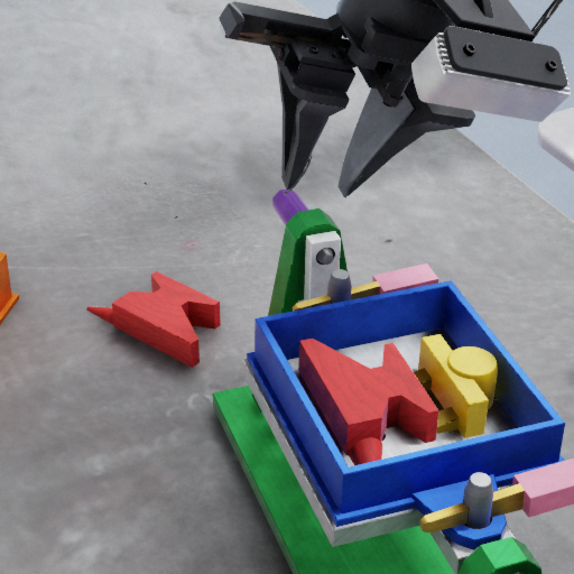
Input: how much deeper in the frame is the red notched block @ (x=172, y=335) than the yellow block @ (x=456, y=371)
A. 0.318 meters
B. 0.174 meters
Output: B. 0.174 meters
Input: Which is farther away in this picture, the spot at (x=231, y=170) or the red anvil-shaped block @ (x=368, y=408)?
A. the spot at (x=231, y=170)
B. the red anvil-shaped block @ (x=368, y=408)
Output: A. the spot at (x=231, y=170)
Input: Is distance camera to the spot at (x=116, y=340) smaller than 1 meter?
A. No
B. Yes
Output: B. Yes
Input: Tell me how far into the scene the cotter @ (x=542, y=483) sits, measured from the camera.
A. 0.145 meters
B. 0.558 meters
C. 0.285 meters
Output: B. 0.558 meters
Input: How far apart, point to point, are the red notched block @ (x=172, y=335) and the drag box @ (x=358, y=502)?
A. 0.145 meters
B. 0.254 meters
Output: B. 0.254 meters
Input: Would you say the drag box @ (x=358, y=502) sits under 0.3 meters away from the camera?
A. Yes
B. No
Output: B. No
